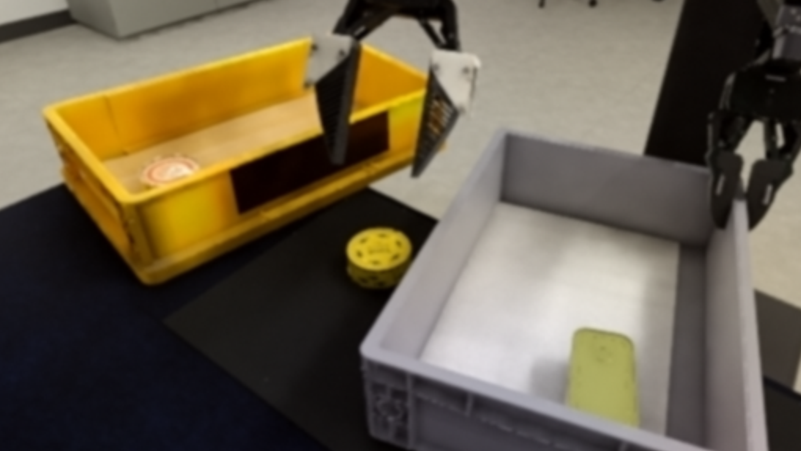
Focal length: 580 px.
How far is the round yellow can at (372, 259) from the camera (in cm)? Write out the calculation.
Actual size ≈ 7.0 cm
Edges: (349, 259), (411, 259)
Size in the image = 411 − 349 = 62 px
Depth = focal length × actual size / size in the image = 580 × 7.0 / 62 = 65.5 cm
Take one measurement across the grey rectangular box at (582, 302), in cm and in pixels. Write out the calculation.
Actual size ≈ 31.8 cm
Edges: (387, 302), (753, 302)
Size in the image = 753 − 387 = 366 px
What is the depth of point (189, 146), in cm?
86.2
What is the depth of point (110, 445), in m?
0.497
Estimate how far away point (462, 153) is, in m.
2.361
